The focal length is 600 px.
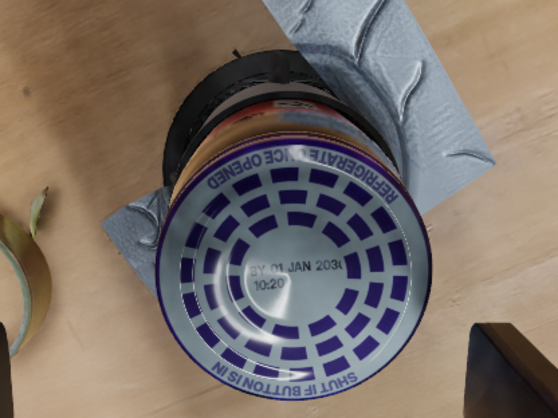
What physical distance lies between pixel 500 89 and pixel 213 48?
125mm

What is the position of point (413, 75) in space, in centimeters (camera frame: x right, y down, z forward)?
(5.8, -5.7, 26.0)

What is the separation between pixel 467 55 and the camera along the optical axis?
25.9 centimetres

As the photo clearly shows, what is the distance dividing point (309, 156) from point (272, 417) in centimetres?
20.4

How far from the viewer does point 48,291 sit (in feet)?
0.90

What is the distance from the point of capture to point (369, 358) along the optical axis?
143mm

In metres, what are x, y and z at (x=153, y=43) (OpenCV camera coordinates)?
(-0.053, -0.070, 0.256)

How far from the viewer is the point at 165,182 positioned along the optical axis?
0.27m

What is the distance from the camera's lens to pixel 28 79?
0.848ft

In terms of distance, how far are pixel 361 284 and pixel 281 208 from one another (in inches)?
1.04

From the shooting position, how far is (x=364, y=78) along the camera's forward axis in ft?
0.84

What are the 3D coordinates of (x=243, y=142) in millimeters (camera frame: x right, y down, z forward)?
(-8, -15, 138)

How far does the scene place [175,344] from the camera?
28.8 centimetres

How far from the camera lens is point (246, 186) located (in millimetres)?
133

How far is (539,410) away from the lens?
8.2 cm
